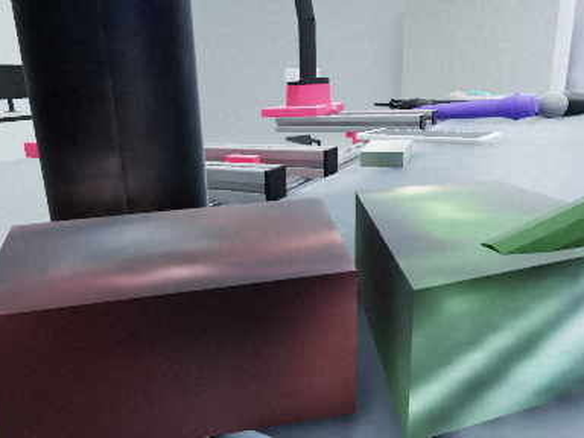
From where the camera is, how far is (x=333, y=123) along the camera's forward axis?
0.90 m

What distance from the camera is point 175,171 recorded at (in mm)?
198

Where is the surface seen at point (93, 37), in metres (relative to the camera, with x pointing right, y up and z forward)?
(-0.075, 0.068, 0.169)

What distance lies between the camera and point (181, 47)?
19.3cm

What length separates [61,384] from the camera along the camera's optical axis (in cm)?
10.7

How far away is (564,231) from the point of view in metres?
0.13

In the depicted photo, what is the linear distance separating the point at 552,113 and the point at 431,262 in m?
0.89

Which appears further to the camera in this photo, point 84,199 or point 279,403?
point 84,199

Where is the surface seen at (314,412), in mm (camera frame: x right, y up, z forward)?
(6, -53, 127)

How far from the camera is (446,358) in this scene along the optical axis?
0.382ft

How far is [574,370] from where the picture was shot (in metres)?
0.14

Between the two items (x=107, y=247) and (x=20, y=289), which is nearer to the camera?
(x=20, y=289)

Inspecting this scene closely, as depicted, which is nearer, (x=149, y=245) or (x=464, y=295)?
(x=464, y=295)

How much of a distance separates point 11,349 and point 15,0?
14.3 cm

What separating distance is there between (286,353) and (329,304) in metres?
0.02

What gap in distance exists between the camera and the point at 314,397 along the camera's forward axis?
125 millimetres

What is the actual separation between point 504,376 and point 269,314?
64mm

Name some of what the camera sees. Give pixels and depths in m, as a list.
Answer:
- purple microphone (530, 105): 0.856 m
- reddish-brown box (166, 309): 0.108 m
- white phone (461, 136): 0.644 m
